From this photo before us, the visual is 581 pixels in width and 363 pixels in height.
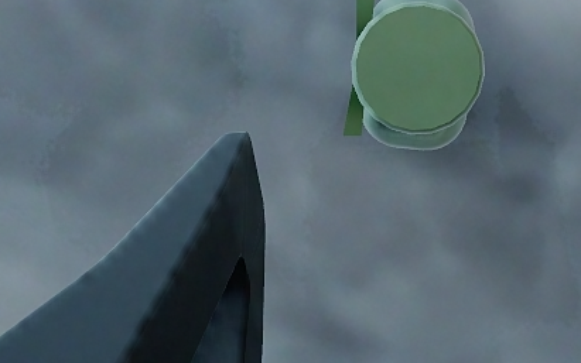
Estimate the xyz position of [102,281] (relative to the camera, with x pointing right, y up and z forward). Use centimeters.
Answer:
(-1.5, -0.8, 8.3)

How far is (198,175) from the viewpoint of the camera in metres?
0.10

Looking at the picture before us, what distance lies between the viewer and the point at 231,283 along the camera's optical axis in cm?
11.2

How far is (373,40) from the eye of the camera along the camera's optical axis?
0.14 metres

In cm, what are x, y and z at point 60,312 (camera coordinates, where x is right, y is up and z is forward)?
(-1.7, -1.0, 7.9)

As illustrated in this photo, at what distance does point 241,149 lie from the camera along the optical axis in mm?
111

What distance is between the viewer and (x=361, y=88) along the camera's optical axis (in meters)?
0.14

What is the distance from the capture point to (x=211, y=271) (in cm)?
9.6

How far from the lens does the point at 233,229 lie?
0.344ft

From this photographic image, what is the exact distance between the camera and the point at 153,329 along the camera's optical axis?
0.08 meters

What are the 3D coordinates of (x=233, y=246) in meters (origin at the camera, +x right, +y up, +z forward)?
(-0.006, -0.006, 0.105)

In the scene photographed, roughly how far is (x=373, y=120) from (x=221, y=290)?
0.310ft

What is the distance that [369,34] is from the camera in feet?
0.45
